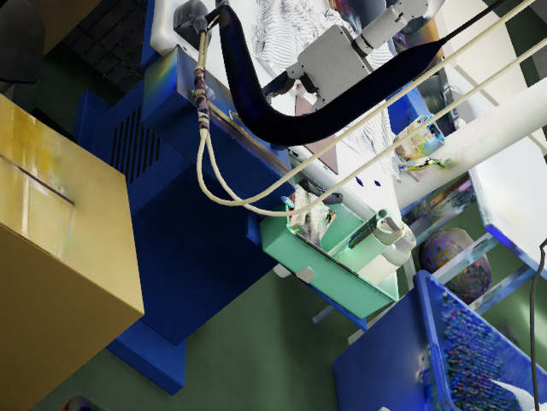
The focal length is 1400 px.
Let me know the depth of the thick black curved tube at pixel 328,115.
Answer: 2.89 m.
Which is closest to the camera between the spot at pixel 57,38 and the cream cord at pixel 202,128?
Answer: The cream cord at pixel 202,128.
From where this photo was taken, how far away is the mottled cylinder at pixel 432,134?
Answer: 3.87 m.
